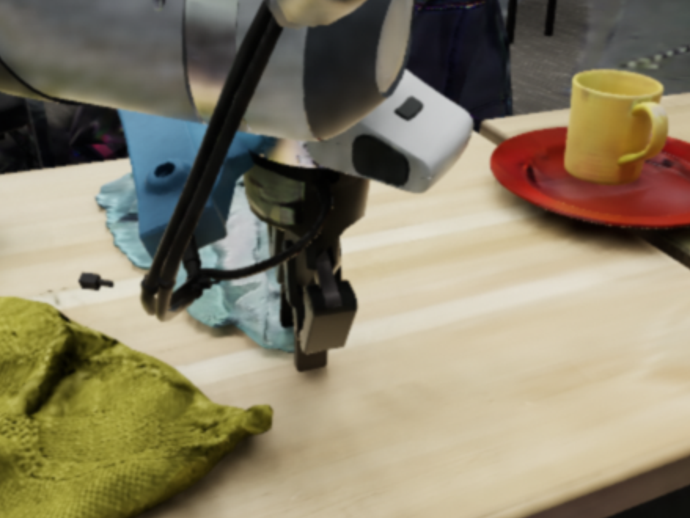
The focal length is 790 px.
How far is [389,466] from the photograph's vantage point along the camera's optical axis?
1.524 ft

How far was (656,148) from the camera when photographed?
0.748 m

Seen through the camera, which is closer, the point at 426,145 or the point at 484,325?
the point at 426,145

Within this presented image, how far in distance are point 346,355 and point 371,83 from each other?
291mm

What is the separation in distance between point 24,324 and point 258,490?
7.40 inches

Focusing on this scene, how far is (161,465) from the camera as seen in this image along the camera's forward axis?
432 mm

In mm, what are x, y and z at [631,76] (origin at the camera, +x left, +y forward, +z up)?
(-303, 826, 194)

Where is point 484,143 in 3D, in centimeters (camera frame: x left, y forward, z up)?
(-16.6, 93.4, 13.7)

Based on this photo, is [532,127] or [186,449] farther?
[532,127]

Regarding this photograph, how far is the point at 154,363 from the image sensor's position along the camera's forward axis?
512 millimetres

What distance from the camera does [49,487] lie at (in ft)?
1.442

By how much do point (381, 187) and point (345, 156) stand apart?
41.4cm

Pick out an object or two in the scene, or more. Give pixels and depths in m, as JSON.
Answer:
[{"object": "red plate", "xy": [665, 195], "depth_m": 0.791}, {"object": "yellow cloth", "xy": [115, 440], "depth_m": 0.477}, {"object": "yellow mug", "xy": [621, 140], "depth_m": 0.783}]

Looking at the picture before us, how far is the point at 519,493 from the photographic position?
44.5 cm

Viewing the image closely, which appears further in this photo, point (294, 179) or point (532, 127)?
point (532, 127)

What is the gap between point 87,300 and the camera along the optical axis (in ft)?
2.049

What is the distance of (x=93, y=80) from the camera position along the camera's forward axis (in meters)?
0.310

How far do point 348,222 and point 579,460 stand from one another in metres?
0.201
